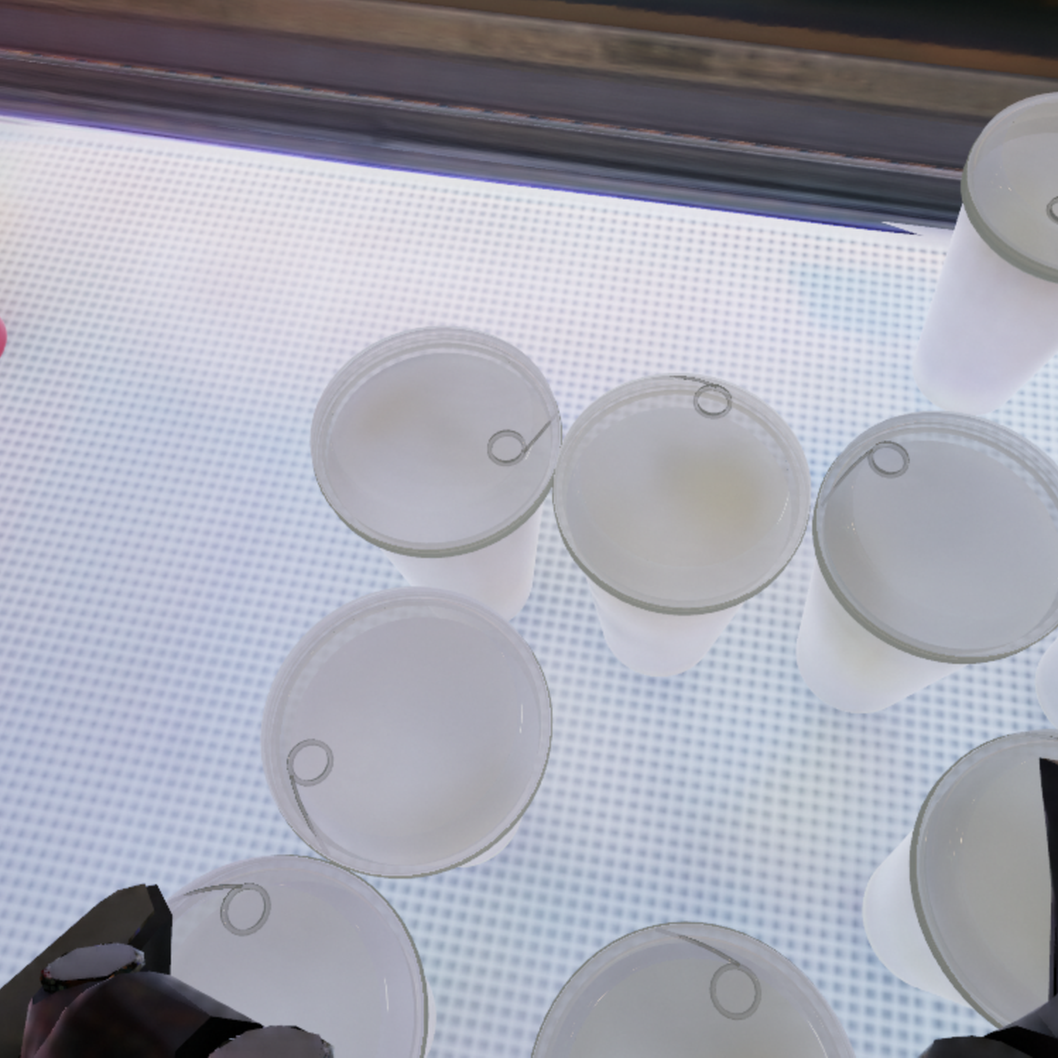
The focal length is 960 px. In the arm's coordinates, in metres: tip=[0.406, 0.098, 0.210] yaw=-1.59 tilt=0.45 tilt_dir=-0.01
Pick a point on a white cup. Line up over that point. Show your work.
White cup: pixel (1047, 239)
Spot straight below the gripper: (586, 961)
Offset right in the image ≈ 0.179 m
Offset up in the image ≈ 0.250 m
Image right, in the arm's axes = (cos(yaw), sin(yaw)) = (cos(-1.59), sin(-1.59)) = (-0.019, -1.000)
Image up, in the arm's axes = (-sin(yaw), cos(yaw)) = (1.000, -0.019)
Move = offset right × image right + offset up × image up = 0.179 × (-0.019, -1.000) + 0.250 × (1.000, -0.019) = (0.247, -0.184) m
New position = tip + move = (0.406, 0.098) + (0.247, -0.184) = (0.653, -0.086) m
Distance to move = √(0.247² + (-0.184)²) = 0.308 m
Lined up before moving (within 0.02 m)? 0.308 ≥ 0.02, so no
